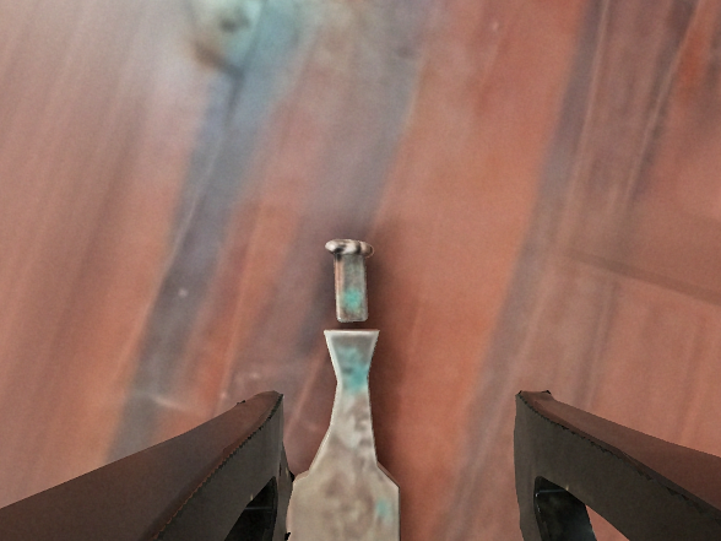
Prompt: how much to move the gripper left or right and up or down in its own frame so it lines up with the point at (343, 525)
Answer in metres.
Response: 0.010 to the left, 0.049 down

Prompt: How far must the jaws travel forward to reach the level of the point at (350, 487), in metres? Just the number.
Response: 0.037

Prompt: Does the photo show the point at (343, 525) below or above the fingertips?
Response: below

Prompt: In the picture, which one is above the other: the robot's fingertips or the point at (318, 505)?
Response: the robot's fingertips

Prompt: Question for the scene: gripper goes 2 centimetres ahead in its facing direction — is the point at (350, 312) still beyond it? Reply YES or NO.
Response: YES

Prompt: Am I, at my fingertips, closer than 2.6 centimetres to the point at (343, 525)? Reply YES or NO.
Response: NO

